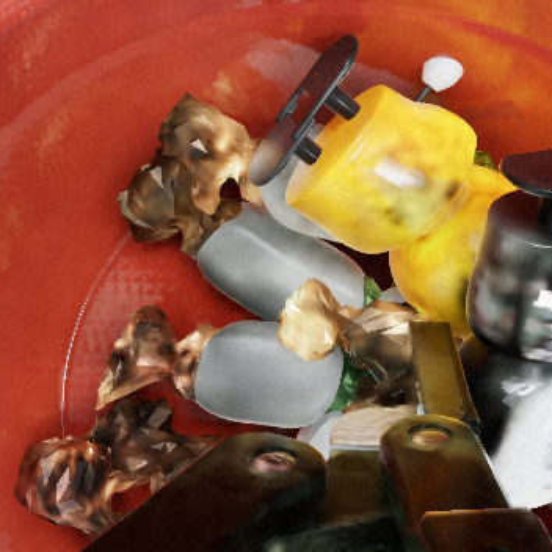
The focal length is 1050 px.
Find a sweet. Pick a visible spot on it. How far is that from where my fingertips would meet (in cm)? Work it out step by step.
Where the fingertips would meet: at (514, 377), depth: about 17.0 cm
Sweet: at (254, 358), depth: about 17.4 cm
Forward = object depth - fingertip depth = 17.4 - 17.0 = 0.4 cm
Right of the fingertips: about -4.3 cm
Down from the fingertips: about -0.3 cm
Straight-line distance = sqrt(forward^2 + right^2 + down^2) = sqrt(0.4^2 + (-4.3)^2 + (-0.3)^2) = 4.3 cm
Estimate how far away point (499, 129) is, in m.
0.172
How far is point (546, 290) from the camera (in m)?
0.141
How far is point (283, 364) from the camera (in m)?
0.174
